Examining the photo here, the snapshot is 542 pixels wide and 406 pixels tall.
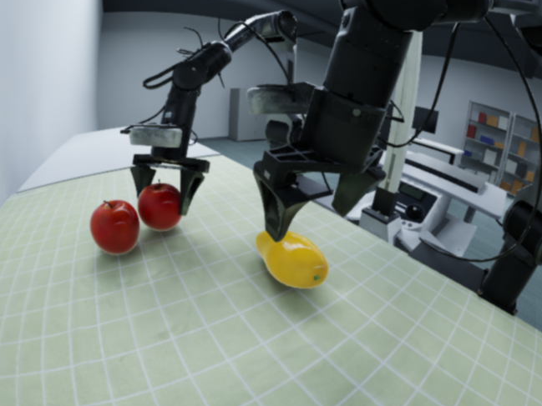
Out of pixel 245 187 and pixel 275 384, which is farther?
pixel 245 187

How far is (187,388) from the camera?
0.512 ft

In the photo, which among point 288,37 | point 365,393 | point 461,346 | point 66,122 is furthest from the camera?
point 66,122

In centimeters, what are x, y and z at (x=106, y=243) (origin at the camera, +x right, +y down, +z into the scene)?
(-22.7, 5.4, 27.6)

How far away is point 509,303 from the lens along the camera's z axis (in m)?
0.211

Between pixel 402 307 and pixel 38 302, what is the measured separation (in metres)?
0.472

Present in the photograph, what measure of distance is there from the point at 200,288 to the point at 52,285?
224 millimetres

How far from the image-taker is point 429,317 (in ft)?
0.759

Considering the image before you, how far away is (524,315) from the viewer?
86.2cm

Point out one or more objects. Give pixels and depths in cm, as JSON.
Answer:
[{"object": "red apple", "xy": [119, 223], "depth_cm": 28.2}]

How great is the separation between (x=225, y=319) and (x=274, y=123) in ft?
1.667

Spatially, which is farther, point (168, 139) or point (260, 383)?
point (168, 139)

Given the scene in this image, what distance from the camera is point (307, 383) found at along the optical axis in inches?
6.69

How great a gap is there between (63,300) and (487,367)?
512 millimetres

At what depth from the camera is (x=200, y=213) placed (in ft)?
1.486

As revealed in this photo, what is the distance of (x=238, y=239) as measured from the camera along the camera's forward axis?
1.249ft

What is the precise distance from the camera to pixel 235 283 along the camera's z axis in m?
0.288

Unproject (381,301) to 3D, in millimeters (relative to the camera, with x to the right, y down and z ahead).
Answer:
(138, 124, 264)
